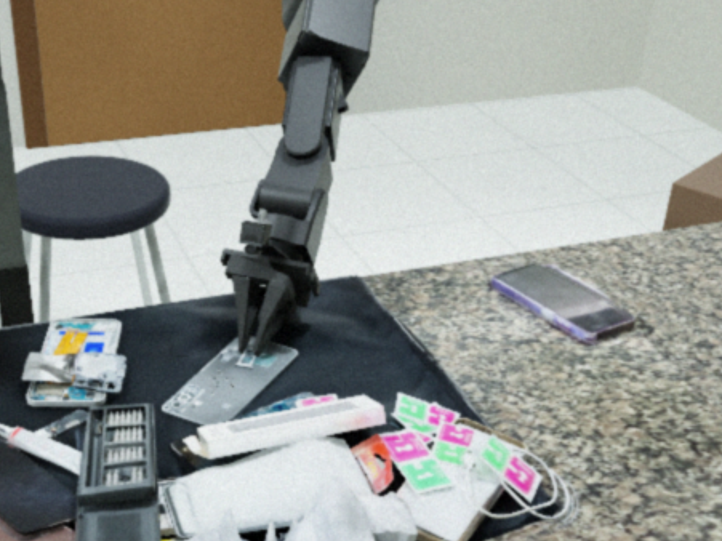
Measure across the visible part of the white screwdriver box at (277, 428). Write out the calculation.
True size ≈ 18.1 cm
Edges: (188, 446), (383, 407)
Size in the image = √((383 - 188)² + (446 - 407)²) = 199 px
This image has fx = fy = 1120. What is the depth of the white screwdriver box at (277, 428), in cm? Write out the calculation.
Depth = focal length · true size / size in the image = 1120 · 18.1 / 199 = 101.9 cm
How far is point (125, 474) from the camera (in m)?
0.981
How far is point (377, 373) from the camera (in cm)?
118.7
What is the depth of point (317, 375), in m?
1.180
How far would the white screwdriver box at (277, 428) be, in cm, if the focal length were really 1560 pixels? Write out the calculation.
Depth = focal length · true size / size in the image = 1560 · 18.1 / 199 = 141.9 cm
